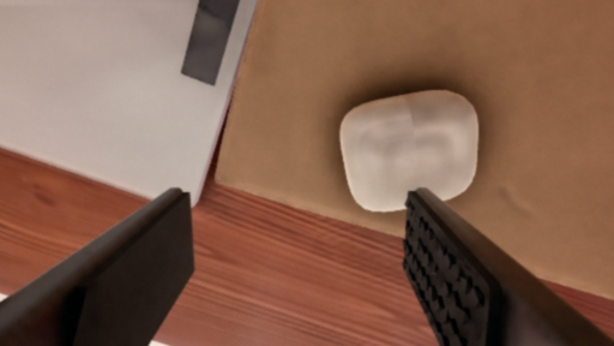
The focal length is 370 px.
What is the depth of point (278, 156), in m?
0.16
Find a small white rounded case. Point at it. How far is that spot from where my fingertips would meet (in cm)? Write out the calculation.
Where the fingertips would meet: pixel (298, 230), depth ≈ 10.7 cm
Small white rounded case: pixel (378, 144), depth ≈ 12.8 cm
Forward = object depth - fingertip depth = 12.8 - 10.7 = 2.1 cm
Right of the fingertips ≈ 2.7 cm
Down from the fingertips ≈ -2.5 cm
Distance = √(forward² + right² + down²) = √(2.1² + 2.7² + (-2.5)²) = 4.2 cm
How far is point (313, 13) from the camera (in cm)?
13.4
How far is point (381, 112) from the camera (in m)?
0.13
